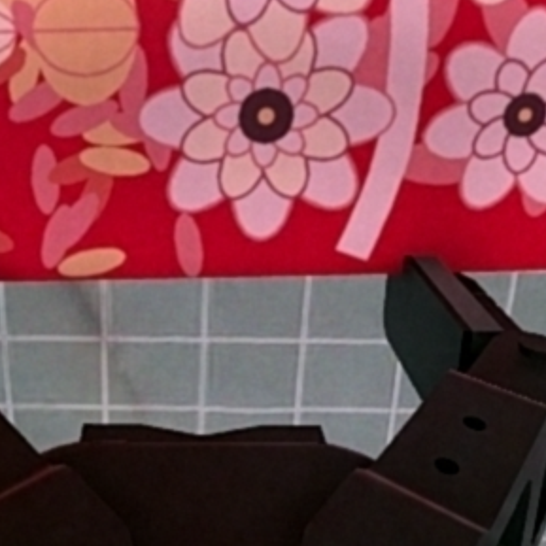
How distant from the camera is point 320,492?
82mm

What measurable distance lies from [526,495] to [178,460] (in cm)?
4.1

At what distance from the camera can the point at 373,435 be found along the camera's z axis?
376mm

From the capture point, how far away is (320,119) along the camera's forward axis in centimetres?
12.8

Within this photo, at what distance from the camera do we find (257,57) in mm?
121

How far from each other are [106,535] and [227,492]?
0.067 feet

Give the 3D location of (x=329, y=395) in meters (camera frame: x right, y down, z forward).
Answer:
(0.026, 0.059, 0.362)

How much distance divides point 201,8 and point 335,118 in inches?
1.29

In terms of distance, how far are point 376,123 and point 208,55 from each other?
3.5cm

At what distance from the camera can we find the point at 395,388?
1.197 ft

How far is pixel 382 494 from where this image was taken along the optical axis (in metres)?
0.071

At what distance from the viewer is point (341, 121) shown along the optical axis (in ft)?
0.422

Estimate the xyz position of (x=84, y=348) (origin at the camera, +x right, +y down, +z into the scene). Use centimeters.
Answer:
(-9.2, 3.6, 32.9)

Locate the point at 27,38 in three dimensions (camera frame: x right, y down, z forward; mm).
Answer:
(-44, -42, 112)

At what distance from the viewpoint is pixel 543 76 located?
0.131m

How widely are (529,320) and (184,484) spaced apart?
30.7 centimetres

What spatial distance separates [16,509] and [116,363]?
0.912 feet

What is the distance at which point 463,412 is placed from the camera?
0.088 m
